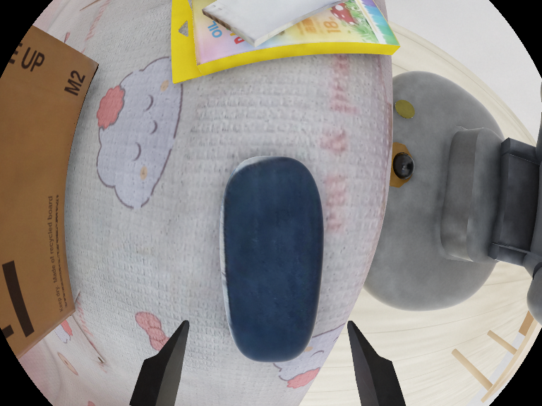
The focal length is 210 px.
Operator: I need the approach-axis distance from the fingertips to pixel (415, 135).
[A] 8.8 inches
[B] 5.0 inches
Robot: [A] 8.8 inches
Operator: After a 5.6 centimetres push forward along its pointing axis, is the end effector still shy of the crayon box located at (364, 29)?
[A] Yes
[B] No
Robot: [A] Yes
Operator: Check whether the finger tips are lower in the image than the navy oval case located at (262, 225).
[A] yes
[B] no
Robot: [A] yes
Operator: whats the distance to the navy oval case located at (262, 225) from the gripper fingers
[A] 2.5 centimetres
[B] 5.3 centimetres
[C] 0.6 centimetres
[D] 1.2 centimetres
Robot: [B] 5.3 centimetres
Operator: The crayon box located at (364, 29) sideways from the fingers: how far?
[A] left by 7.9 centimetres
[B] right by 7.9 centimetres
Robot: [B] right by 7.9 centimetres
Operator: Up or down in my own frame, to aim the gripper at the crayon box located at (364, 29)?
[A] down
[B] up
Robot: [B] up
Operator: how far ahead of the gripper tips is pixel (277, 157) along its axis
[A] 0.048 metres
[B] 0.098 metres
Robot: [A] 0.048 metres
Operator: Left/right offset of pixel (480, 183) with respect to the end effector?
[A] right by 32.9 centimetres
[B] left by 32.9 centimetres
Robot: [A] right by 32.9 centimetres
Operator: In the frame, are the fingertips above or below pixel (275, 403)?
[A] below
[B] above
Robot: [B] above
